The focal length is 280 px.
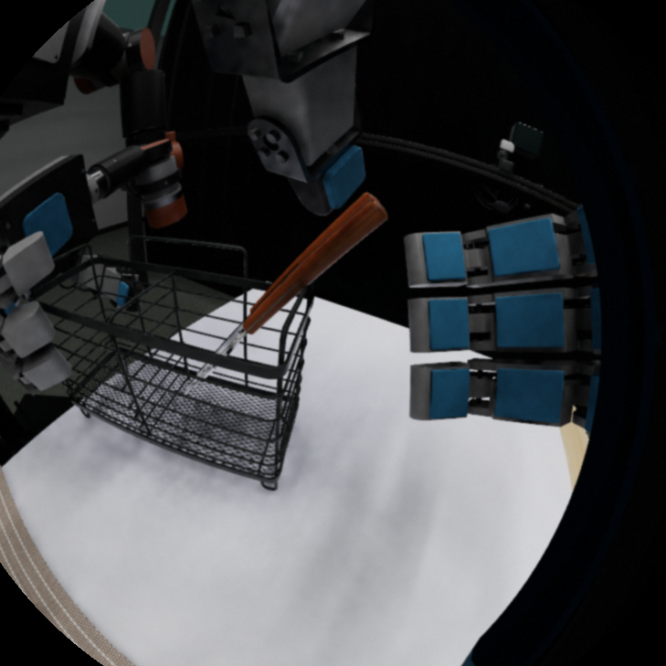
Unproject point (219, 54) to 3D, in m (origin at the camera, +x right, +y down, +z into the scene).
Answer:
(-0.026, -0.062, 0.037)

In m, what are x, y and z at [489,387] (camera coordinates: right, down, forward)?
(0.075, 0.027, 0.120)

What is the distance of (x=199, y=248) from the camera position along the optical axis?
58.54 inches

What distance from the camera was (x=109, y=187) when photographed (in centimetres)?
22.7

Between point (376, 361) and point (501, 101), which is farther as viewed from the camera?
point (501, 101)

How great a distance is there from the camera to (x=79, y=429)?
174 mm

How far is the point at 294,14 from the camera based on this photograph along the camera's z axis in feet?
0.089

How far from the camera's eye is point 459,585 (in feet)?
0.424

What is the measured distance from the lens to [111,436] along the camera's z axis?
0.183 meters

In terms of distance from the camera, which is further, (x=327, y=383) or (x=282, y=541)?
(x=327, y=383)

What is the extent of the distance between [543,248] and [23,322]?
26.2 centimetres

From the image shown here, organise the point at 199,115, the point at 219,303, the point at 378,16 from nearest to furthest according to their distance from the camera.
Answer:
the point at 378,16 < the point at 199,115 < the point at 219,303

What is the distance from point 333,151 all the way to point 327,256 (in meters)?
0.057

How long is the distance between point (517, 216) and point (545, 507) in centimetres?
98.5

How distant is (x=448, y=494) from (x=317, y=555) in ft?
0.390

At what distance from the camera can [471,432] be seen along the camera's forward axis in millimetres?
259

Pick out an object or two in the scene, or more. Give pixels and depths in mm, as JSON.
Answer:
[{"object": "black wire utensil holder", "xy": [210, 358], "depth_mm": 112}, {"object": "brown handled knife", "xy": [363, 220], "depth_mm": 124}]

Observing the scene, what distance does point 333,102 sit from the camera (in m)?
0.063
